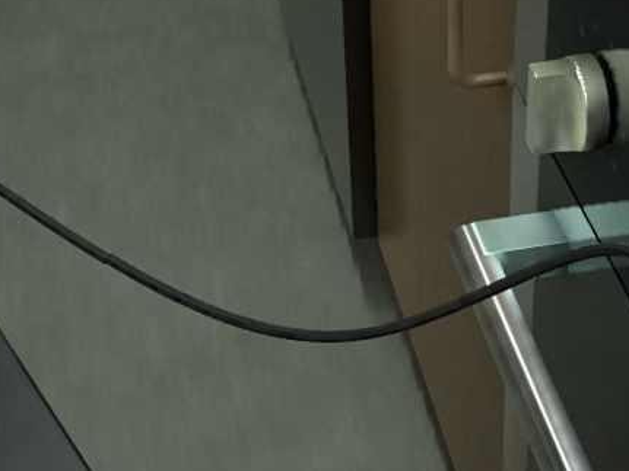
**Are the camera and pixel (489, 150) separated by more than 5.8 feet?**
no

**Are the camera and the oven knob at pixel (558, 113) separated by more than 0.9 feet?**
yes

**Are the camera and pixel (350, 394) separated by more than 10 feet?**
no

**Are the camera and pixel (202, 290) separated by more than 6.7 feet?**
no

